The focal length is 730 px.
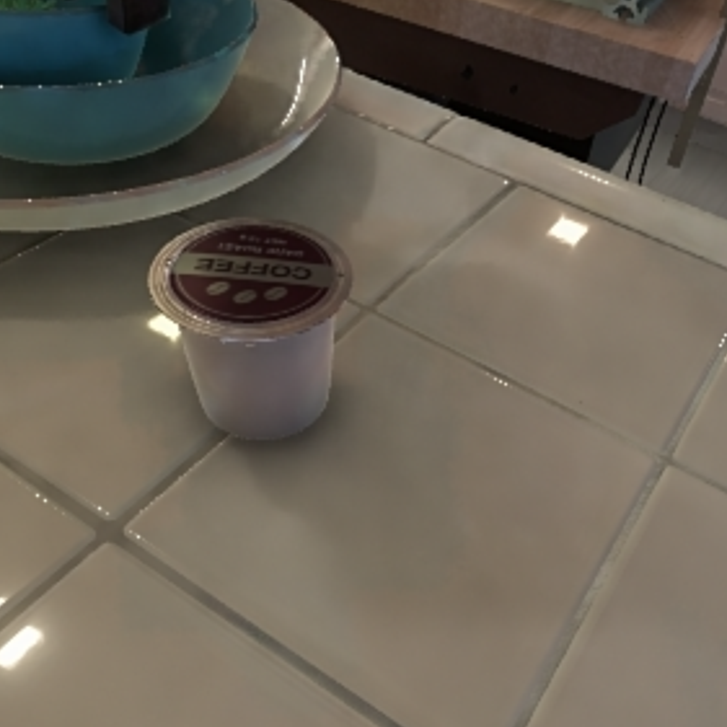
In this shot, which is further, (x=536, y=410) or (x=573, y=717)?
(x=536, y=410)

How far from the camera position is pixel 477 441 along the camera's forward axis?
0.21 meters

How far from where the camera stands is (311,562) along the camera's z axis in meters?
0.18

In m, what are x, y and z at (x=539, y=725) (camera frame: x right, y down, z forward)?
(0.039, 0.081, 0.155)

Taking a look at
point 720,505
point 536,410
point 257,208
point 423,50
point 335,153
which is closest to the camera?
point 720,505

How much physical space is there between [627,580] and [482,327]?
0.337ft

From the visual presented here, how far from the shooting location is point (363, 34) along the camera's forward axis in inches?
28.93

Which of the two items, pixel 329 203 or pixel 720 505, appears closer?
pixel 720 505

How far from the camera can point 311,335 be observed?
0.19 metres

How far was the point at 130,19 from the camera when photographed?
26.0cm

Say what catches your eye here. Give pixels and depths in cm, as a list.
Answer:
- teal bowl (187, 45): 34.8 cm

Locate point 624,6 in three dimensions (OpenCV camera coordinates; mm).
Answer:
(233, -314, 649)

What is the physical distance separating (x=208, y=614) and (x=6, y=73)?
191 millimetres

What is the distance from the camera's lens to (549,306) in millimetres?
261

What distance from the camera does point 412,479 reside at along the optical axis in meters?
0.20

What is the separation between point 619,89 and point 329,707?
616 mm

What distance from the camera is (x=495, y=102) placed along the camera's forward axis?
0.70 metres

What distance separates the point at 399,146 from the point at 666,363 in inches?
6.43
